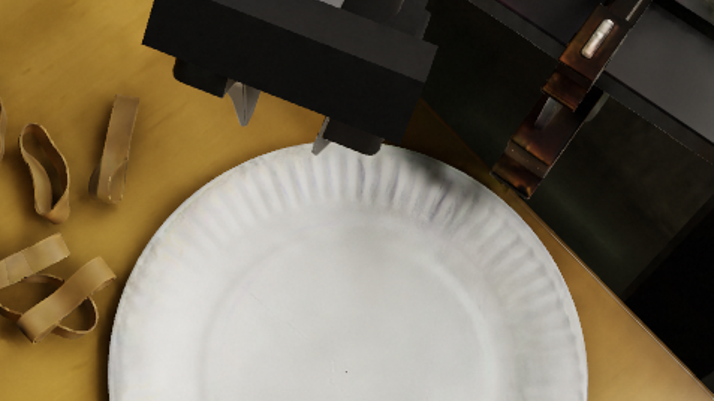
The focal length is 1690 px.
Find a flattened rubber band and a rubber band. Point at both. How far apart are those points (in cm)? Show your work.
Flattened rubber band: pixel (71, 295), depth ≈ 80.9 cm
Rubber band: pixel (60, 216), depth ≈ 83.2 cm
Gap in the image plane ≈ 3.8 cm
Depth gap = 83.2 − 80.9 = 2.3 cm
Straight-line distance = √(gap in the image plane² + depth gap²) = √(3.8² + 2.3²) = 4.4 cm
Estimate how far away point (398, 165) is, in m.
0.84
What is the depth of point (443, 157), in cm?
85.2
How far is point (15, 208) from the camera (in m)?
0.84
